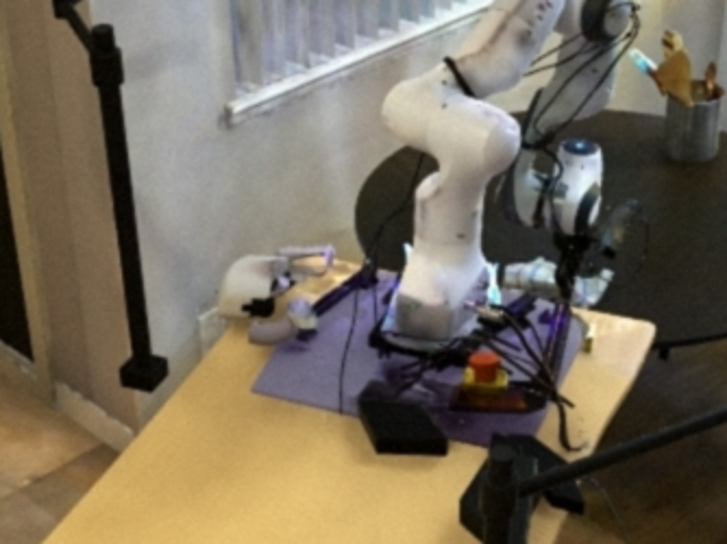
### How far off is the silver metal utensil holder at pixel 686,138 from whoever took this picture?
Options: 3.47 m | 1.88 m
3.47 m

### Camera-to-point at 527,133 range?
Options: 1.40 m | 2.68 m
2.68 m

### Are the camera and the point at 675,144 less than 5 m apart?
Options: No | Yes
Yes

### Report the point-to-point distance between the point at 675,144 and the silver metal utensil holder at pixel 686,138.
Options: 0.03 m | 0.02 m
0.03 m

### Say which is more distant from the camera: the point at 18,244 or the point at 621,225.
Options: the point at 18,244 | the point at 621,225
the point at 18,244

